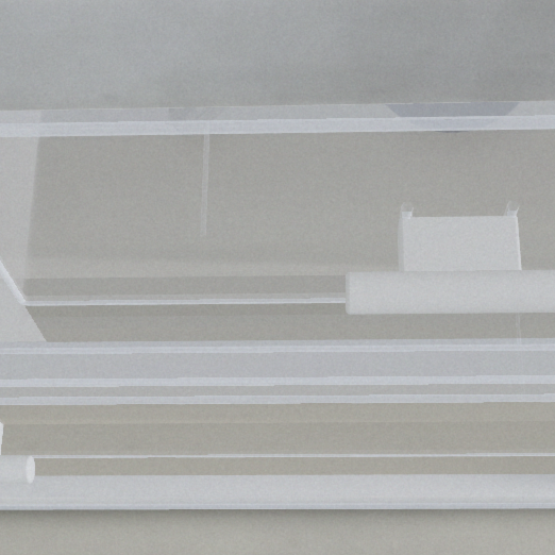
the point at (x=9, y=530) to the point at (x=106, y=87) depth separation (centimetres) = 21
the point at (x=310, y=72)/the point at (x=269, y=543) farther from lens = point at (x=269, y=543)
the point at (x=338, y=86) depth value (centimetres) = 10
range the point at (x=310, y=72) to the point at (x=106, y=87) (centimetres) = 2
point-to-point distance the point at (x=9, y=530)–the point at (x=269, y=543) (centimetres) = 8
